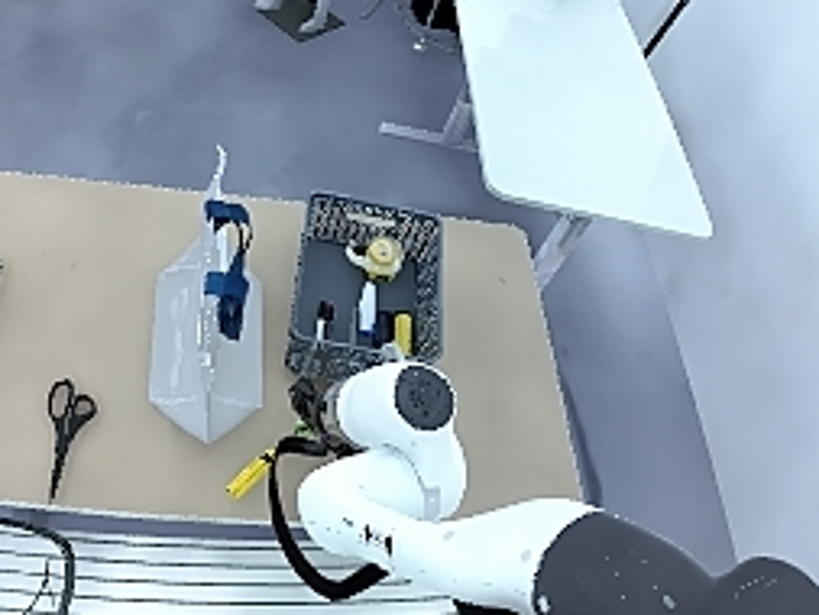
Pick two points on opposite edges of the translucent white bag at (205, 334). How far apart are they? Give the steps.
True span: about 34.1 cm
Edges: (205, 195), (205, 442)
Span in the image = 442 - 195 = 247 px
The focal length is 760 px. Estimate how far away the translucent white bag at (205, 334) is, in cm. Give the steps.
Distance = focal length * true span / span in the image = 760 * 34.1 / 247 = 104.9 cm
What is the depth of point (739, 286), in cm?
241.4
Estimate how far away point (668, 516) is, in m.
2.26
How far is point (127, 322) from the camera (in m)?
1.11
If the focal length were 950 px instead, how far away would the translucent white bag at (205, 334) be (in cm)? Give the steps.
Distance = focal length * true span / span in the image = 950 * 34.1 / 247 = 131.2 cm
